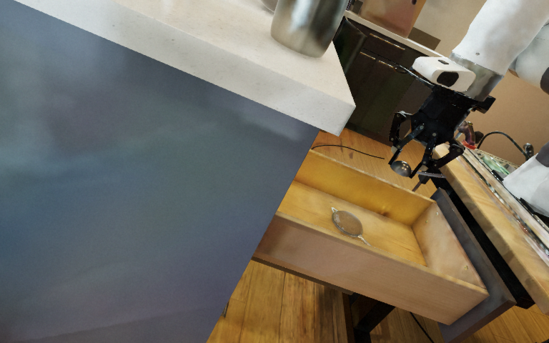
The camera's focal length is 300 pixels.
Taking depth into account, the open wooden drawer at pixel x=416, y=254 and the spot at x=364, y=267 are 24.6 centimetres apart.
The distance from the camera to the silver scoop at pixel x=404, y=169 is 59.8 centimetres.
Measured from the camera, the strainer at pixel x=350, y=223 is 64.8 centimetres away.
The distance of the strainer at pixel x=350, y=223 from the silver scoop at pixel x=404, y=169 is about 15.6 centimetres.
Between the open wooden drawer at pixel x=416, y=254 and the spot at x=14, y=16, the one closer to the camera is the spot at x=14, y=16.
Checking the spot at x=533, y=41 against the spot at x=118, y=120, the one with less depth is the spot at x=118, y=120.
